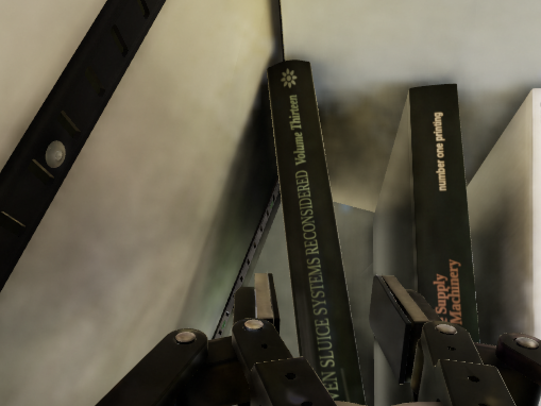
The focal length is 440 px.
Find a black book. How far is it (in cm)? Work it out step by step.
Position in the image: (300, 146)
Edge pixels: (286, 239), (337, 231)
Size in the image = sqrt((337 - 286)^2 + (239 - 231)^2) = 52 px
Physical size: about 2.4 cm
Distance from the camera = focal length * physical size / size in the image = 440 * 2.4 / 52 = 20.3 cm
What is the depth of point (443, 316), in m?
0.18
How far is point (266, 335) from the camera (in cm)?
11.5
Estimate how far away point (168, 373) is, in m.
0.10
